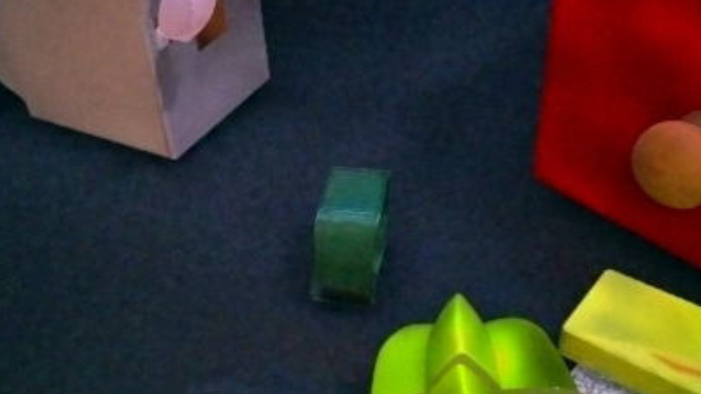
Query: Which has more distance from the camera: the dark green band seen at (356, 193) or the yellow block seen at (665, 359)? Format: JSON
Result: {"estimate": "dark green band"}
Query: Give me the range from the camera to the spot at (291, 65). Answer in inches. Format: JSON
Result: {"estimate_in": 15.0}
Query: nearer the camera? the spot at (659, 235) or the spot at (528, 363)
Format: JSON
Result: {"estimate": "spot at (528, 363)"}
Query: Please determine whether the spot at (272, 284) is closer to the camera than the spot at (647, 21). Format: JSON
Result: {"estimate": false}
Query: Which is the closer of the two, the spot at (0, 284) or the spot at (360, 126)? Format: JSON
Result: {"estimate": "spot at (0, 284)"}
